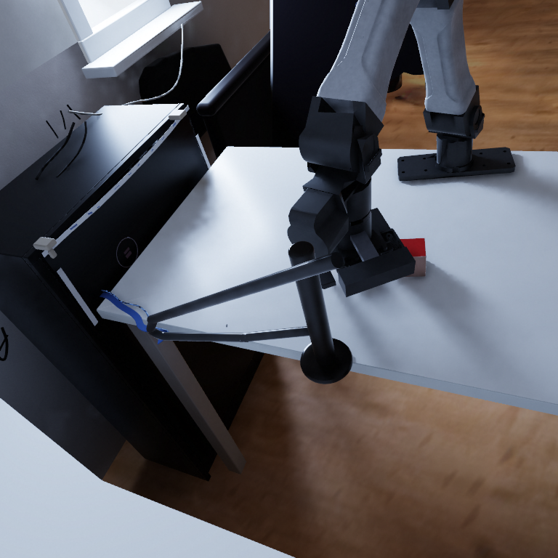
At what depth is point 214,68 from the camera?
1489mm

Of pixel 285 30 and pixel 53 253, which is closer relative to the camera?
pixel 53 253

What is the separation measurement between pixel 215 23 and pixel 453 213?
4.001 feet

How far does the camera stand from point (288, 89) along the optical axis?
52.05 inches

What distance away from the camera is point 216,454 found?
1314 mm

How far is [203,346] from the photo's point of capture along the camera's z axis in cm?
114.2

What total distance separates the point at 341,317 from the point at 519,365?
0.762 ft

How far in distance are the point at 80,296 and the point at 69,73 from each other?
0.62 m

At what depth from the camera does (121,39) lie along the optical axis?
1.18m

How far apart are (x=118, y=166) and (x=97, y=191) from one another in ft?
0.23

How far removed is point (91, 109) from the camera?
1.14 meters

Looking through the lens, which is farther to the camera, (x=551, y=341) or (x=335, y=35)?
(x=335, y=35)

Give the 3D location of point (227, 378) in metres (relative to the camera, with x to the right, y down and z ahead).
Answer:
(-0.146, 0.280, 1.276)

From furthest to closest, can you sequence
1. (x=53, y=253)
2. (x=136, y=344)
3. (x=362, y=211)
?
(x=136, y=344), (x=53, y=253), (x=362, y=211)

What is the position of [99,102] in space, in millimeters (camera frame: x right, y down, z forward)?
(-454, -449, 1155)

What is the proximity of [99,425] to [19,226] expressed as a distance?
0.76m

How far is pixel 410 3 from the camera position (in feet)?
1.60

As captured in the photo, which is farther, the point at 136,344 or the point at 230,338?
the point at 136,344

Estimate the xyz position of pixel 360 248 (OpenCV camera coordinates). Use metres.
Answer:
(0.101, -0.038, 0.570)

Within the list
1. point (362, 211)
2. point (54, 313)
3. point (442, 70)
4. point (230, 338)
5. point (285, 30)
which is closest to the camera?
point (362, 211)

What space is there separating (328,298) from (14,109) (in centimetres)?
78.4

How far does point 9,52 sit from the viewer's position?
930 millimetres

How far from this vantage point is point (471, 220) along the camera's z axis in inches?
29.15
